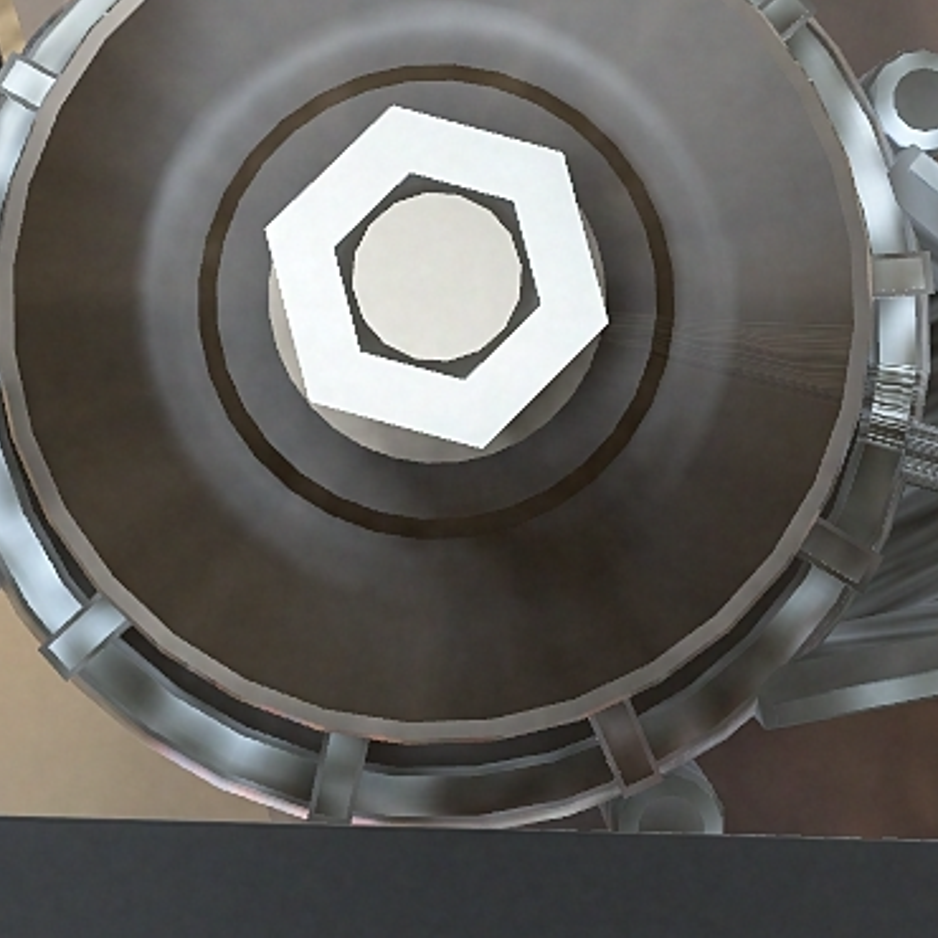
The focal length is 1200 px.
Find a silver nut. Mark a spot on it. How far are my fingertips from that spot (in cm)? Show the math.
Where the fingertips would meet: pixel (454, 169), depth ≈ 10.5 cm
Silver nut: pixel (470, 409), depth ≈ 8.4 cm
Forward = object depth - fingertip depth = 8.4 - 10.5 = -2.1 cm
Right of the fingertips ≈ 0.1 cm
Down from the fingertips ≈ 2.0 cm
Straight-line distance = √(forward² + right² + down²) = √((-2.1)² + 0.1² + 2.0²) = 2.9 cm
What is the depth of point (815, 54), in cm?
14.3
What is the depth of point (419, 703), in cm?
10.0
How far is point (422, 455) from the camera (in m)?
0.099
